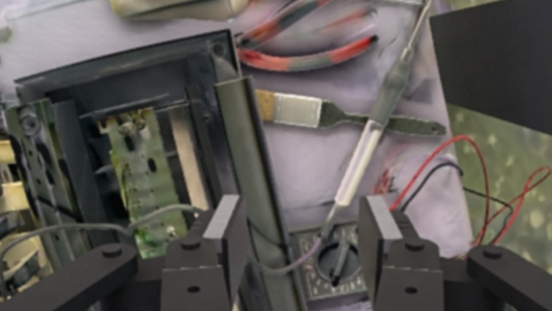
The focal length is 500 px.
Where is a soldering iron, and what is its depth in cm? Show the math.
Location: (397, 79)
Edge pixels: (319, 237), (431, 4)
Apparent span = √((431 - 319)² + (237 - 4)²) = 259 px
True span ≈ 20.4 cm
Distance from the camera = focal length × true span / apparent span = 500 × 20.4 / 259 = 39.4 cm
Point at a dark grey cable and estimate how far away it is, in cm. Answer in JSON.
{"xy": [180, 207], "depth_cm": 30.8}
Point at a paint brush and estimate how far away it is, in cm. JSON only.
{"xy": [325, 116], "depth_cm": 38.9}
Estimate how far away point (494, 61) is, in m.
0.55
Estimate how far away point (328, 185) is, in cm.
40.5
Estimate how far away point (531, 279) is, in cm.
9.7
